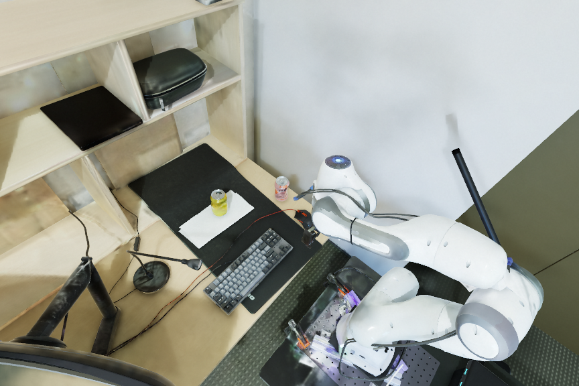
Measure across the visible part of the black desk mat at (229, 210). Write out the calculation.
True size ≈ 40.5 cm
Opposite edges: (190, 250), (254, 186)
Size in the image = √((254 − 190)² + (250 − 186)²) = 91 px
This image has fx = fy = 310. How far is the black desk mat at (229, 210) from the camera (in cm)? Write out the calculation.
Depth = focal length × true size / size in the image = 310 × 40.5 / 91 = 138.0 cm
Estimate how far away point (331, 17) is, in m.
1.229
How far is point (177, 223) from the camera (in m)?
1.298
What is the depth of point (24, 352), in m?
0.538
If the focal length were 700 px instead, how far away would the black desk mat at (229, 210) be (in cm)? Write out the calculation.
Depth = focal length × true size / size in the image = 700 × 40.5 / 91 = 311.5 cm
